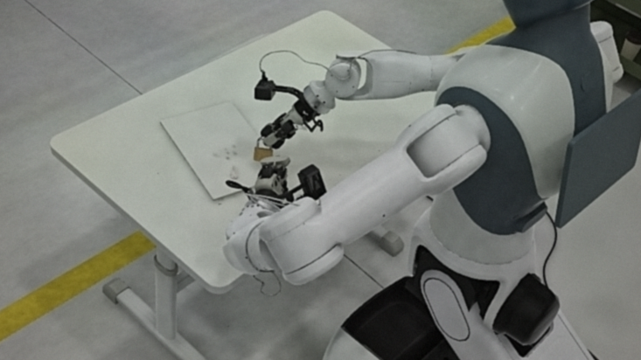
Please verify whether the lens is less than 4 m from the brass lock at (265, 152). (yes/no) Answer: yes
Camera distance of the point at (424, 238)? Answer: 1.69 m
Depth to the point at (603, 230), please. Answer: 2.86 m
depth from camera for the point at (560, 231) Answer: 2.83 m
